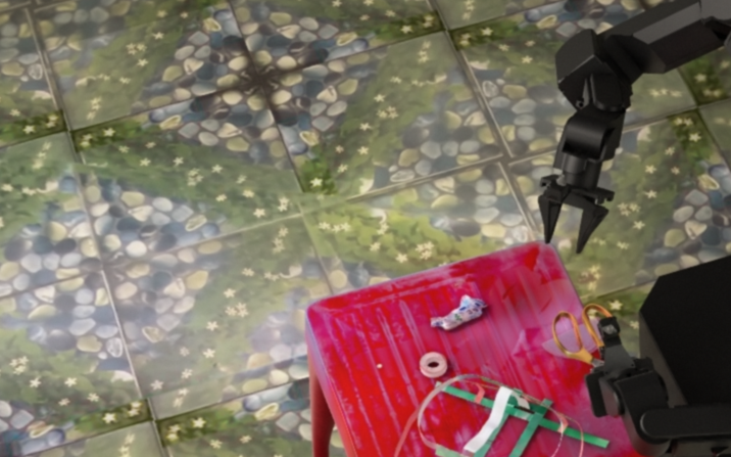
> How far away from the viewer does the yellow handled scissors seen at (577, 356) sit?
13.0 feet.
> How far away from the viewer does the small white packet seen at (474, 308) sit?
13.9 feet.
> How far away from the viewer does point (379, 414) sit?
13.6 feet.
> How far away from the viewer does point (547, 428) sit?
13.4 feet.
